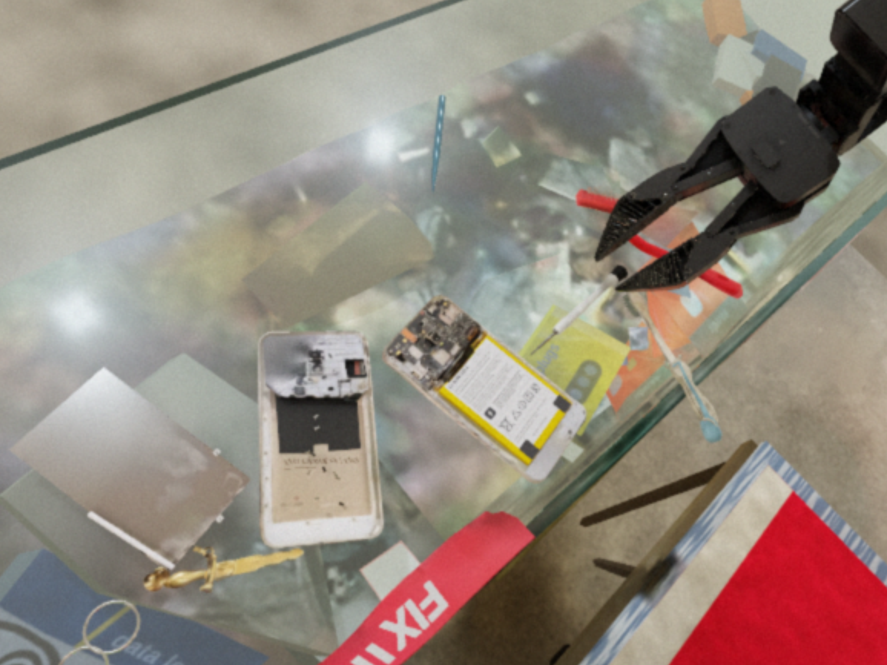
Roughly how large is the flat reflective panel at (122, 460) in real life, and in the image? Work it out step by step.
Actual size ≈ 12.8 cm
Edges: (53, 411), (211, 525)
Size in pixels = √((211 − 53)² + (525 − 411)²) = 195 px
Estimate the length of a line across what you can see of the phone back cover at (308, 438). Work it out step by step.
Actual size ≈ 8.0 cm
Edges: (259, 440), (375, 437)
Size in pixels = √((375 − 259)² + (440 − 437)²) = 116 px
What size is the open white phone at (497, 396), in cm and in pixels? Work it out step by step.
Actual size ≈ 14.1 cm
Edges: (406, 324), (549, 438)
Size in pixels = √((549 − 406)² + (438 − 324)²) = 183 px
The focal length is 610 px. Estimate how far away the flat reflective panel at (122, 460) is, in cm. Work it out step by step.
Distance from the camera = focal length × actual size ÷ size in pixels = 610 × 12.8 ÷ 195 = 40.0 cm
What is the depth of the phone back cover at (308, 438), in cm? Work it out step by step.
Distance from the camera = focal length × actual size ÷ size in pixels = 610 × 8.0 ÷ 116 = 42.1 cm
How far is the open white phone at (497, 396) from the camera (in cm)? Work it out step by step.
Distance from the camera = focal length × actual size ÷ size in pixels = 610 × 14.1 ÷ 183 = 47.0 cm
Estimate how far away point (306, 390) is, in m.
0.434
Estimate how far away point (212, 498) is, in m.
0.397
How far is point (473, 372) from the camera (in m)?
0.468
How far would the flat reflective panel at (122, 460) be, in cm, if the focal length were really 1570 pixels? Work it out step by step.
Distance from the camera = focal length × actual size ÷ size in pixels = 1570 × 12.8 ÷ 195 = 103.1 cm
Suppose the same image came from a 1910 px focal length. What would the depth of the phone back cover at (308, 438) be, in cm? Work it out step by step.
Distance from the camera = focal length × actual size ÷ size in pixels = 1910 × 8.0 ÷ 116 = 131.7 cm
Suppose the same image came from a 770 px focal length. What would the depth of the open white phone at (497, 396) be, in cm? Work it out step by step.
Distance from the camera = focal length × actual size ÷ size in pixels = 770 × 14.1 ÷ 183 = 59.3 cm
